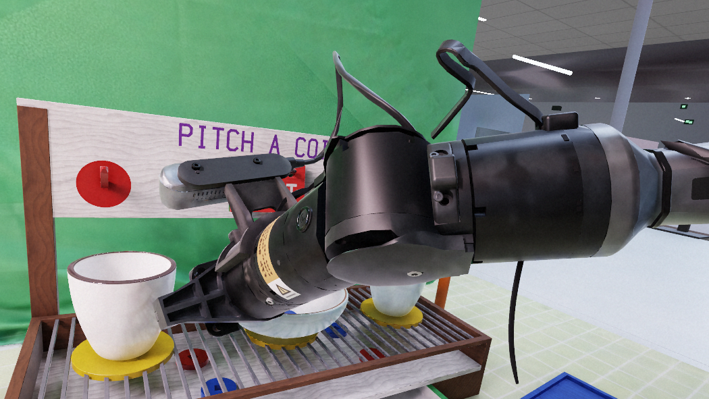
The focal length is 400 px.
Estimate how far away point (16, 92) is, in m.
0.421
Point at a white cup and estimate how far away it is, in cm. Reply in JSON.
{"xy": [120, 291], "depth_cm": 28.7}
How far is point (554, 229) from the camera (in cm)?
15.3
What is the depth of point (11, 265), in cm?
42.7
